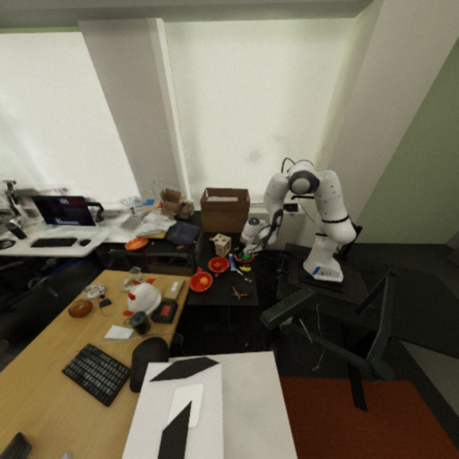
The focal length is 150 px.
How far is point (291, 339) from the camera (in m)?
1.480
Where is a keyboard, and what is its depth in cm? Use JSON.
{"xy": [88, 364], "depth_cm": 74.3}
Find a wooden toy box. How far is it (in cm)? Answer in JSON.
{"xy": [225, 246], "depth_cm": 139.8}
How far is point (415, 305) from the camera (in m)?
0.819
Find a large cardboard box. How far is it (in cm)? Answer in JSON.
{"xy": [232, 213], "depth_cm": 157.7}
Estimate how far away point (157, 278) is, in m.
1.182
